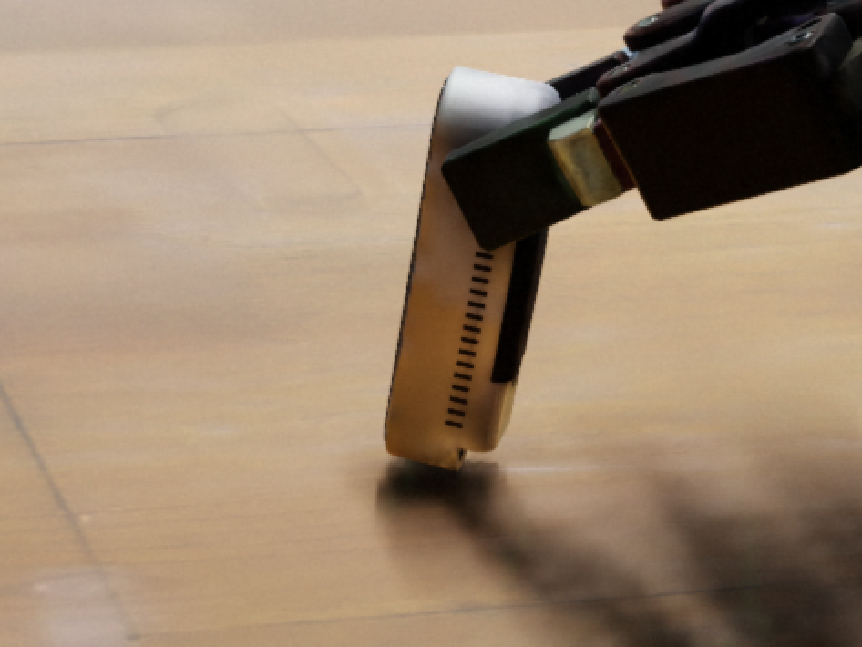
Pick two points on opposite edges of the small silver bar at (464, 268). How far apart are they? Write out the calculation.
Actual size ≈ 2.8 cm
Opposite edges: (410, 260), (539, 281)
Apparent size = √((539 - 410)² + (281 - 260)²) = 131 px
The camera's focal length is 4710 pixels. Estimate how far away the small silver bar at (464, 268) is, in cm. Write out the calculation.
Distance = focal length · actual size / apparent size = 4710 · 2.8 / 131 = 100.7 cm
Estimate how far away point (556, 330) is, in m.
1.107
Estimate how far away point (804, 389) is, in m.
1.079
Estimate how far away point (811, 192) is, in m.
1.211
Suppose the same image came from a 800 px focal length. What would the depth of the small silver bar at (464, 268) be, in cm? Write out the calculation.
Distance = focal length · actual size / apparent size = 800 · 2.8 / 131 = 17.1 cm
